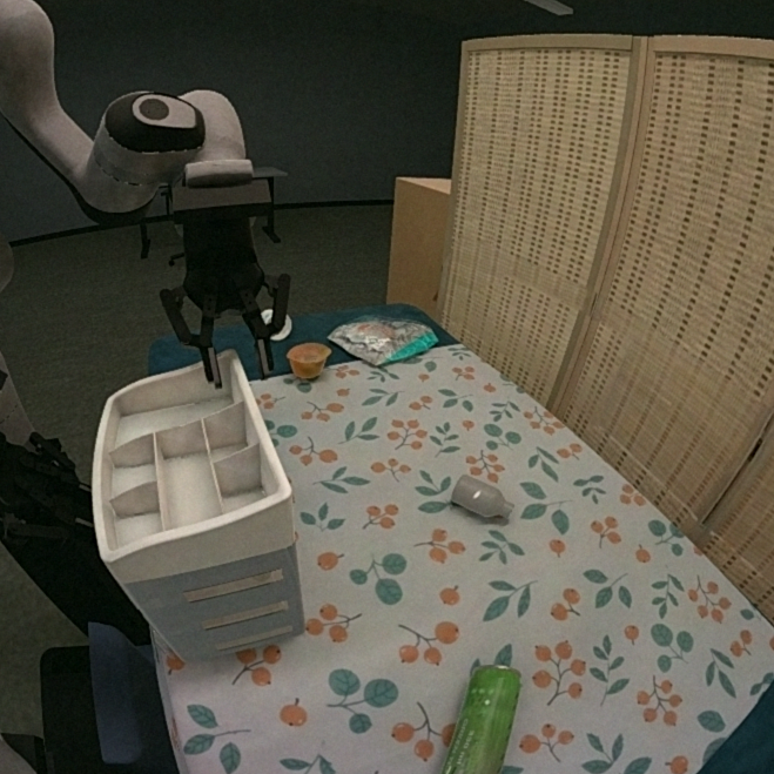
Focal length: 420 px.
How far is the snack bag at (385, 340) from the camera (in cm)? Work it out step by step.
True size ~ 22.4 cm
Edge pixels: (332, 333), (428, 347)
Apparent size = sqrt((428 - 332)**2 + (347 - 333)**2) = 97 px
Depth = focal length * true size / apparent size = 420 * 22.4 / 97 = 97.0 cm
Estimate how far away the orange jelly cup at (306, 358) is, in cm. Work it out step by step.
True size ~ 7.6 cm
Edge pixels: (298, 375), (314, 343)
Apparent size = sqrt((314 - 298)**2 + (375 - 343)**2) = 36 px
Depth = focal length * true size / apparent size = 420 * 7.6 / 36 = 88.7 cm
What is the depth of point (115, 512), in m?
0.30
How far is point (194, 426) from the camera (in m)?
0.36
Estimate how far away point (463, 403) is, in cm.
79.5
